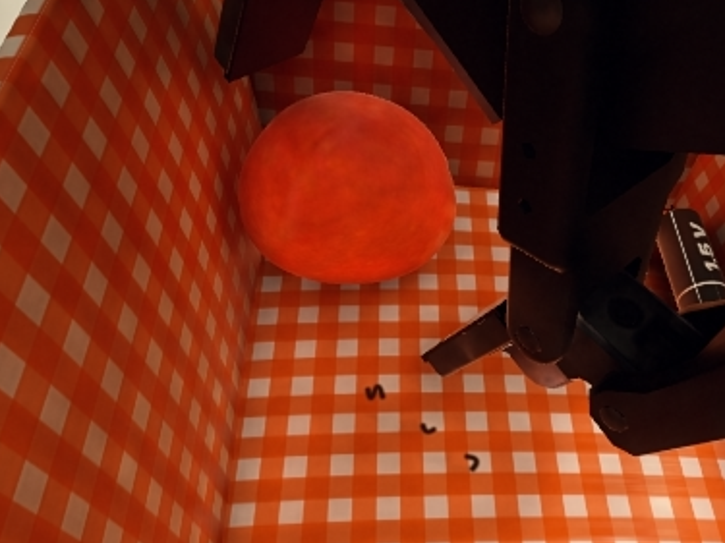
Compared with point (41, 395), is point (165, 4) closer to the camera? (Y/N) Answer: N
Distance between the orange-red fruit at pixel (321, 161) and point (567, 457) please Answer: 8.8 cm
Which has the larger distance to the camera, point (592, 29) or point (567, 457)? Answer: point (567, 457)
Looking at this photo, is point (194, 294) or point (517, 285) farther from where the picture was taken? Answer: point (194, 294)
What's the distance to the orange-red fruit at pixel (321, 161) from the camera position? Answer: 15.8 cm
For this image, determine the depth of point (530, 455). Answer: 16.2 cm
